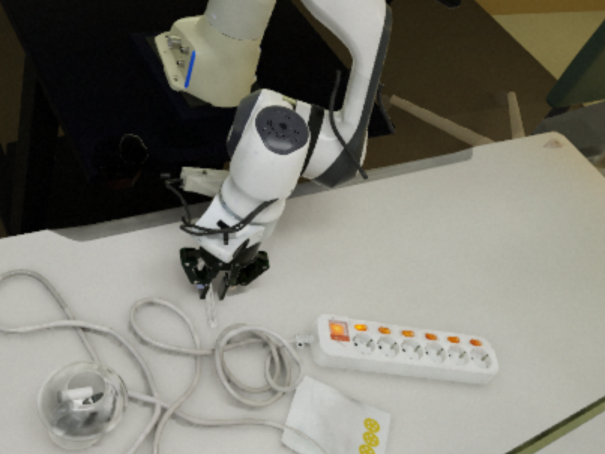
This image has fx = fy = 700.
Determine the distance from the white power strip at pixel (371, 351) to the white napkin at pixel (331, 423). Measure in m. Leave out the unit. 0.14
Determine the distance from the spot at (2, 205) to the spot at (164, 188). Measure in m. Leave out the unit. 0.42
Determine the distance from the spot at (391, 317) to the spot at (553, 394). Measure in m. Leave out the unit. 0.30
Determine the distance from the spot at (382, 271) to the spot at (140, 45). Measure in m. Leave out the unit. 0.62
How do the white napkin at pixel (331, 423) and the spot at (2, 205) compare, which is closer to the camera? white napkin at pixel (331, 423)
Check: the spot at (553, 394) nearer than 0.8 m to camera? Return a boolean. False
